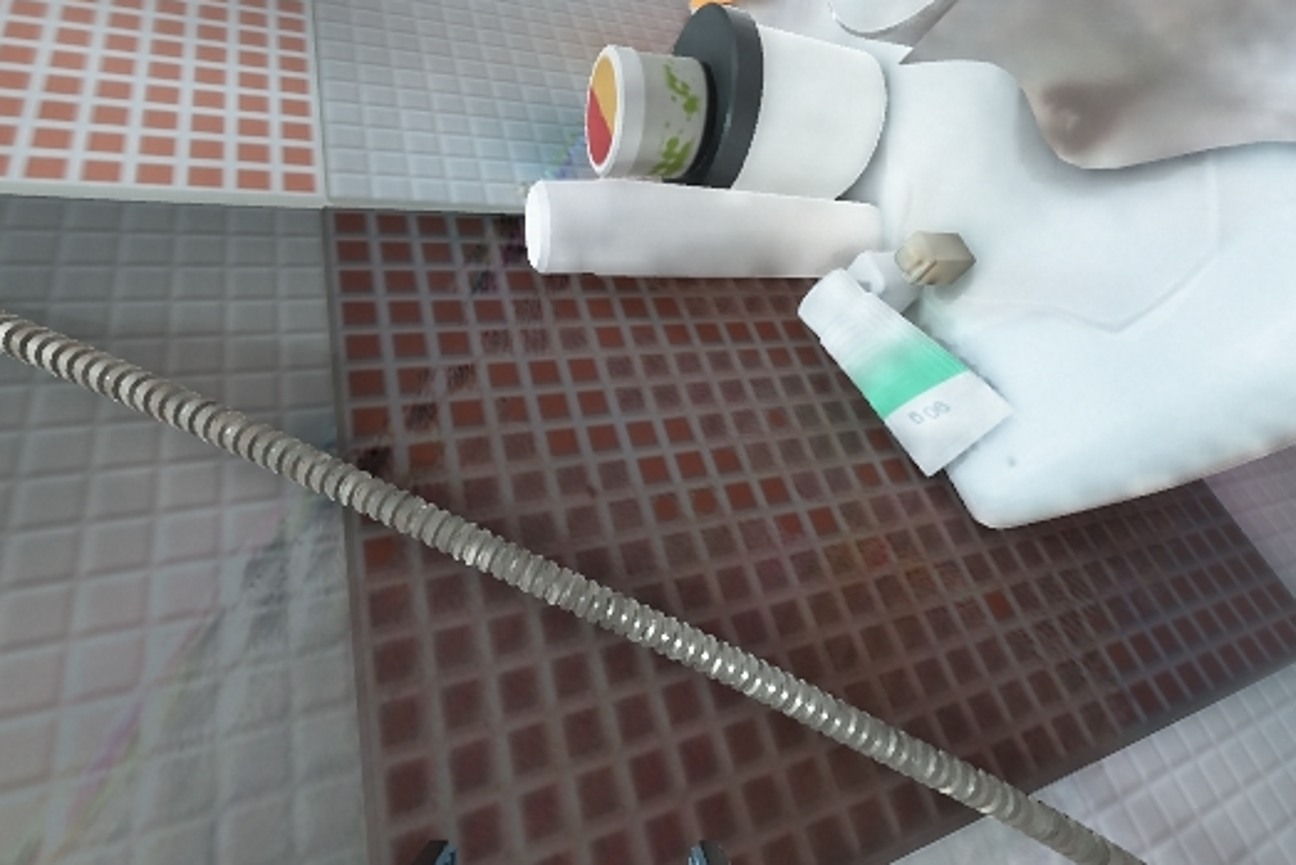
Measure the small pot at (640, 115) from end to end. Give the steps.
Physical size ≈ 7.3 cm
Edges: (587, 107), (715, 126)
Size in pixels = √((715 - 587)² + (126 - 107)²) = 129 px
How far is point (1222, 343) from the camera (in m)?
0.182
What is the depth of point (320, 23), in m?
0.331
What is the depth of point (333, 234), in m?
0.265
